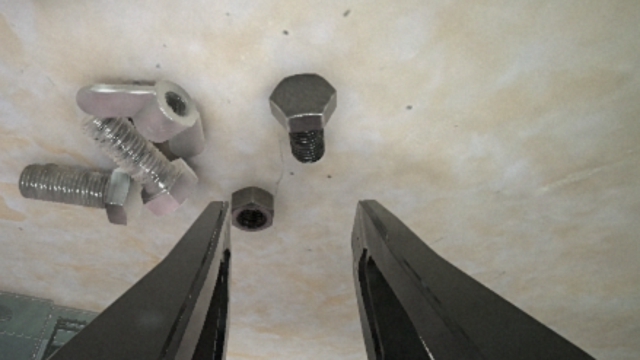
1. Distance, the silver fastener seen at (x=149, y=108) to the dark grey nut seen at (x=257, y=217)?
83 millimetres.
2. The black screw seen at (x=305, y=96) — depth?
140 millimetres.
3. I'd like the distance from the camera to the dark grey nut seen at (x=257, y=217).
199 millimetres.
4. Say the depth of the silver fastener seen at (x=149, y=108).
133 millimetres.
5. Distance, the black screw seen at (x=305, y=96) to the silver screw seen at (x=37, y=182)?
120 millimetres.
